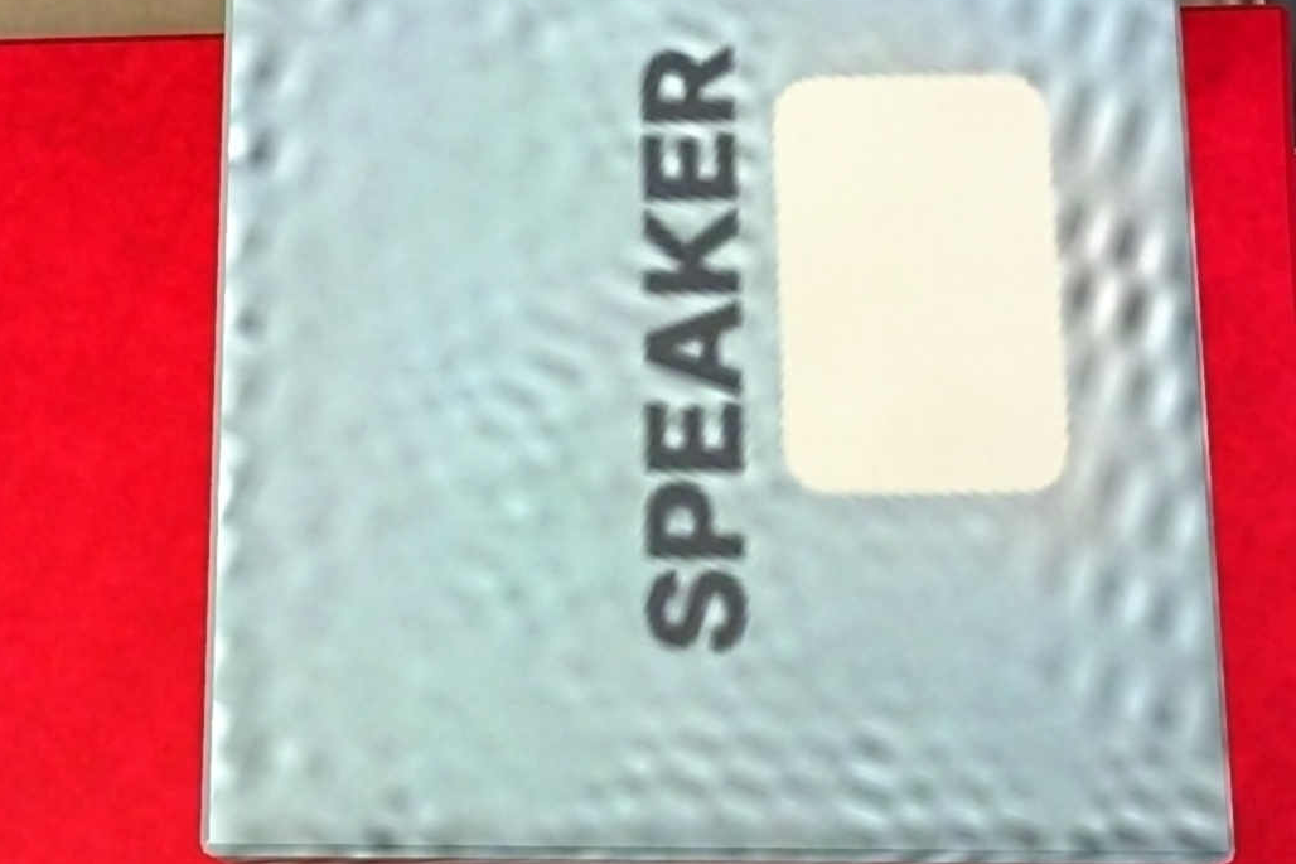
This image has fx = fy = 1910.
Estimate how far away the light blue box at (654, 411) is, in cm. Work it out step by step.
Actual size: about 6.8 cm
Edge pixels: (213, 418), (1206, 404)
Apparent size = sqrt((1206 - 213)^2 + (418 - 404)^2) = 993 px
Depth = focal length * actual size / apparent size = 1910 * 6.8 / 993 = 13.1 cm
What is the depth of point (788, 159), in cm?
13.5
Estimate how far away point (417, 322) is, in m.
0.133
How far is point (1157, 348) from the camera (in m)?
0.131
